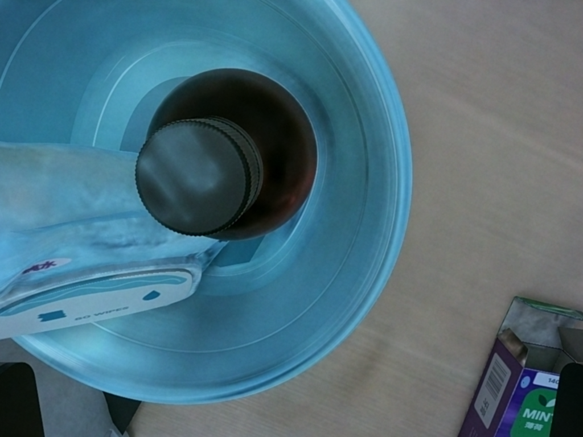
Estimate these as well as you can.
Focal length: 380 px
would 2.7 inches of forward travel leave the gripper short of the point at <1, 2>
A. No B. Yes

B

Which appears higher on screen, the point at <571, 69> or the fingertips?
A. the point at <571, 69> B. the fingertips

A

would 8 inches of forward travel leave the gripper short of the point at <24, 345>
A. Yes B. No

B

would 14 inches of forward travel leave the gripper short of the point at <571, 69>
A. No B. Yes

A

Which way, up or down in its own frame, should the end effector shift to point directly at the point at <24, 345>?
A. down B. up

A

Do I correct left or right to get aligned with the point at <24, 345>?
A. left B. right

A

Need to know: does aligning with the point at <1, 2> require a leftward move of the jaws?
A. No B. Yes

B

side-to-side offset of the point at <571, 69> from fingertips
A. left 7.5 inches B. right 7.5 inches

B

